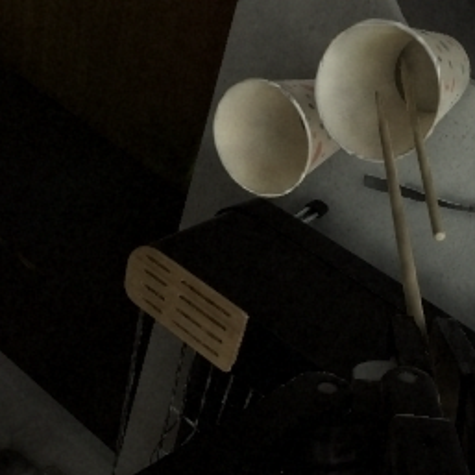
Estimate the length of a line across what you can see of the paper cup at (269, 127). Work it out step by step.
Physical size ~ 8.6 cm
Edge pixels: (250, 77), (293, 189)
Size in the image = sqrt((293 - 250)**2 + (189 - 77)**2) = 120 px
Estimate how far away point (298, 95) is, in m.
0.398
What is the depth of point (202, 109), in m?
1.739
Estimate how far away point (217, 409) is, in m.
0.660
